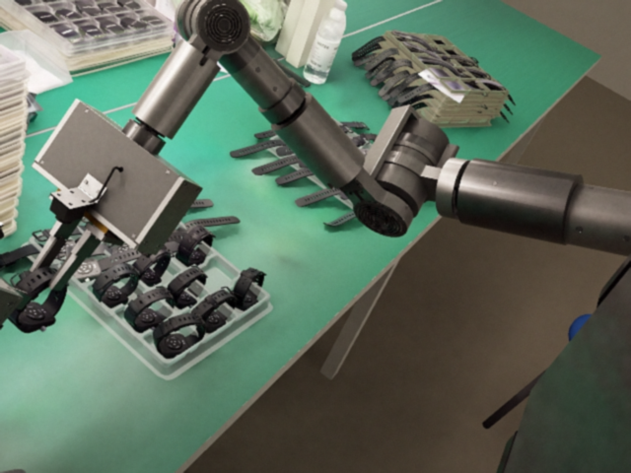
Which one's nearer, the stacked trays at (414, 73) or the clear work tray at (232, 328)?
=> The clear work tray.
what's the real distance the clear work tray at (232, 328) to the stacked trays at (414, 73)
=> Approximately 994 mm.
Figure out whether the point at (374, 422) or the point at (133, 286) is nearer the camera.
=> The point at (133, 286).
What's the depth of the buckled watch at (168, 348) in this frame?
=> Approximately 974 mm.
